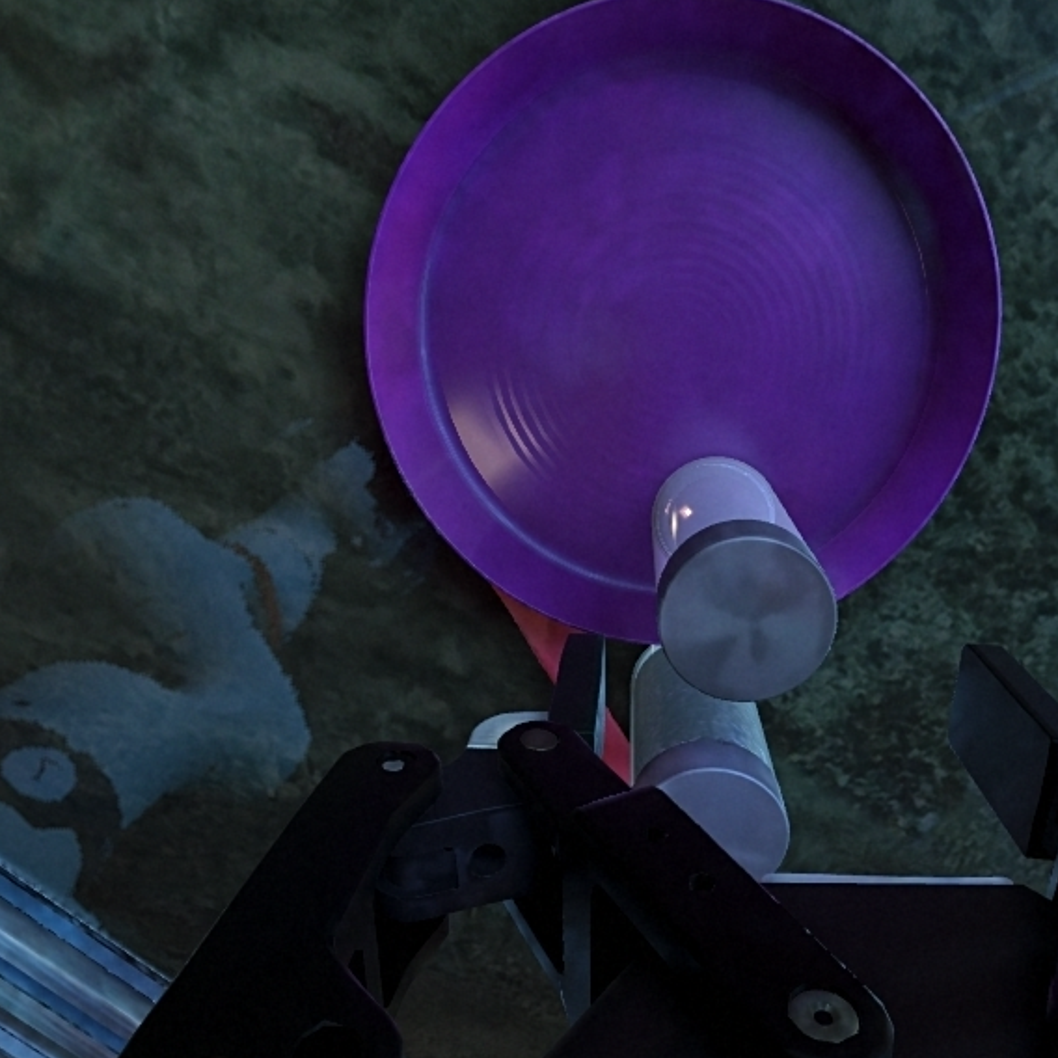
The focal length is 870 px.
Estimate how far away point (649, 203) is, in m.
0.258
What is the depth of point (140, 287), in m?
0.268
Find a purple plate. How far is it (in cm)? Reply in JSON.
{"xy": [706, 220], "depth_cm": 26.0}
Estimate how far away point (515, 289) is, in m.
0.266
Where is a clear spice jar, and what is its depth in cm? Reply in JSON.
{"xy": [712, 477], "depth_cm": 25.6}
